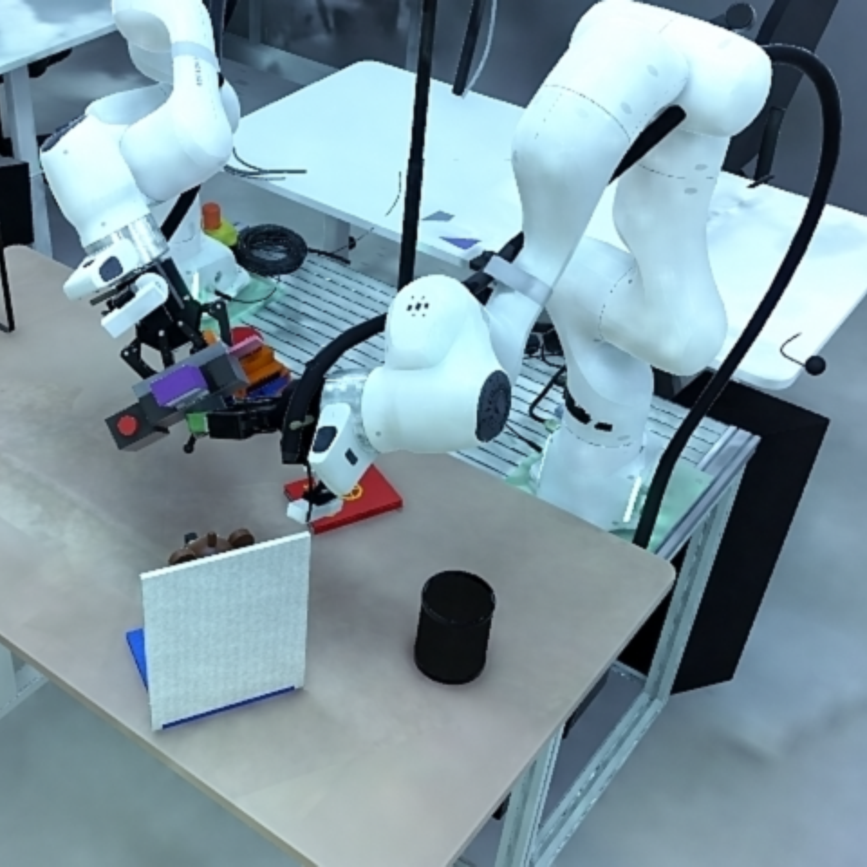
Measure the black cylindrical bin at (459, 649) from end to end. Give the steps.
Actual size ≈ 12.3 cm
Edge pixels: (447, 684), (462, 570)
Size in the image = √((462 − 447)² + (684 − 570)²) = 115 px
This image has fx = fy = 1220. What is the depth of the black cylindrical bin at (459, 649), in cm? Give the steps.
Distance from the camera = focal length × actual size ÷ size in the image = 1220 × 12.3 ÷ 115 = 130.5 cm
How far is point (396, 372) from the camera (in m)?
1.204
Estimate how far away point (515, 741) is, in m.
1.274
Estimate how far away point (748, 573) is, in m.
2.246
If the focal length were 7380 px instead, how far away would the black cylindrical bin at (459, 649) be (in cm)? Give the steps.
Distance from the camera = focal length × actual size ÷ size in the image = 7380 × 12.3 ÷ 115 = 789.3 cm
